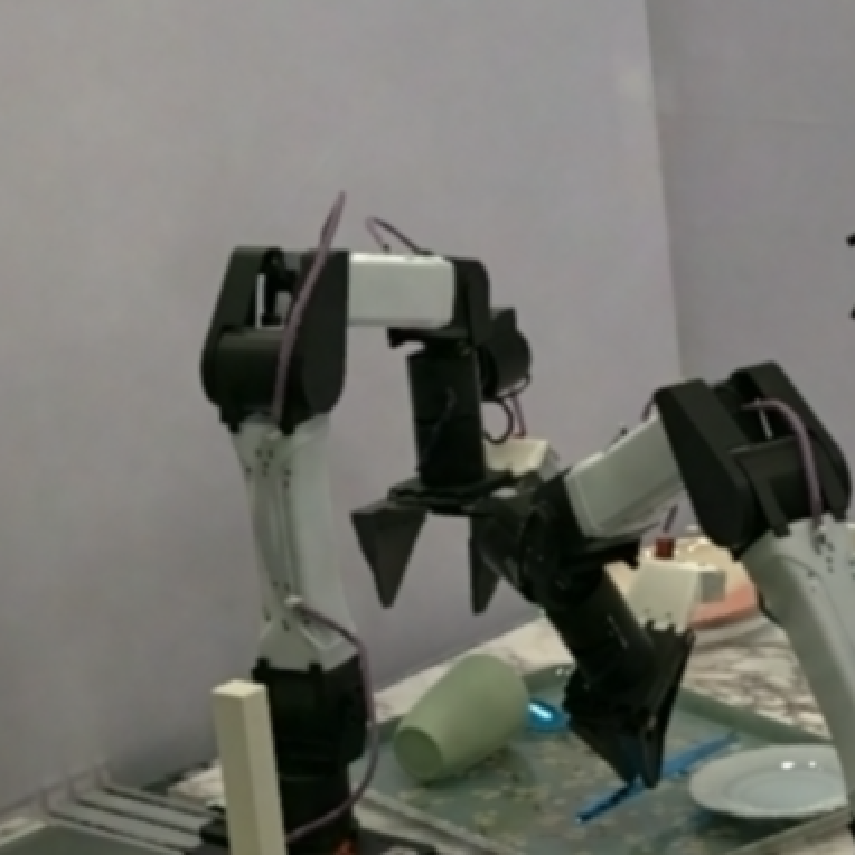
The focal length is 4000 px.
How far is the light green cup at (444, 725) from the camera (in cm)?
332.0
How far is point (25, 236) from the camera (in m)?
3.192
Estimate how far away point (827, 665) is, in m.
2.662
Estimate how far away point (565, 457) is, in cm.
368.0
